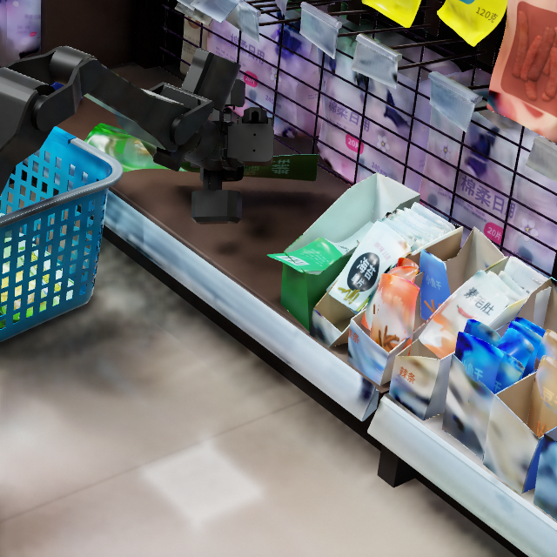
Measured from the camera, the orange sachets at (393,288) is 1.68 m away.
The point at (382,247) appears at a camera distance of 1.75 m.
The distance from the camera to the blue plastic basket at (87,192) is 1.91 m.
